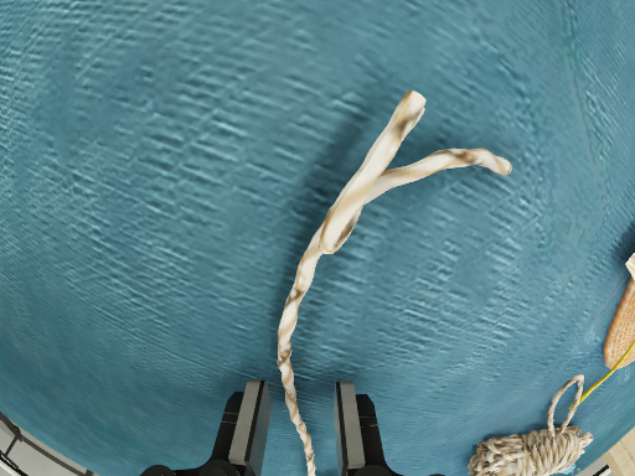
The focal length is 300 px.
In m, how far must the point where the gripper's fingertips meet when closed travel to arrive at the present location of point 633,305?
0.200

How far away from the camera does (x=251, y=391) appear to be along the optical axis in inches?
3.82

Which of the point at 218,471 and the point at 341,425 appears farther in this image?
the point at 341,425

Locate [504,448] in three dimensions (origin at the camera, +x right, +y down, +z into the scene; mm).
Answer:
(128, 144, 140)

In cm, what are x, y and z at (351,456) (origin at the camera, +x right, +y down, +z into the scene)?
(1.0, 6.6, 7.3)

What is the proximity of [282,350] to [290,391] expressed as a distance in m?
0.030

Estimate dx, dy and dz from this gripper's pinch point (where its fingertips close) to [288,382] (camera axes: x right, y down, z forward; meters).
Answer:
(-0.005, -0.010, 0.003)

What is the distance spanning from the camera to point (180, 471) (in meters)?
0.066

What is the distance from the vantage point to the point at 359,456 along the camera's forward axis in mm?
72

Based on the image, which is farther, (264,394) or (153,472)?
(264,394)

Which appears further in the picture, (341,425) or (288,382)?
(288,382)

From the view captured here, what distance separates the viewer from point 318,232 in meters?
0.076

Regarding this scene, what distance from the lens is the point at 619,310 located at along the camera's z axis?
0.107m

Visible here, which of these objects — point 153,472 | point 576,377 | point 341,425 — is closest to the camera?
point 153,472

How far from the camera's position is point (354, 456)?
0.238ft

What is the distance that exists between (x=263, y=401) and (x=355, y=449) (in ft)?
0.128

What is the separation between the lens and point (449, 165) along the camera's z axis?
0.064 metres

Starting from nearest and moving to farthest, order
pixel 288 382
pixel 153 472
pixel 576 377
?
pixel 153 472, pixel 288 382, pixel 576 377

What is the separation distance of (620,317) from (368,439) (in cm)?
16.7

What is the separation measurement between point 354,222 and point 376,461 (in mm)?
74

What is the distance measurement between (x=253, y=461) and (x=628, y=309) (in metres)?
0.211

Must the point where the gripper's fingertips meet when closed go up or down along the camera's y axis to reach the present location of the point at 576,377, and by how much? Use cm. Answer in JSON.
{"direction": "down", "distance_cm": 3.0}

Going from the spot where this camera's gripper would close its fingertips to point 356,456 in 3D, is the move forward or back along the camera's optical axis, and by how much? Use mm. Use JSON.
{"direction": "back", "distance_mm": 30}

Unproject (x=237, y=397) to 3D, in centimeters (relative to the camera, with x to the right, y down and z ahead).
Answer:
(-3.0, 6.0, 9.8)

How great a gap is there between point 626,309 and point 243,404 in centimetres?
21.2

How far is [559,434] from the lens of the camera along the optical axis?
145 mm

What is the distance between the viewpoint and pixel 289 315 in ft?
0.284
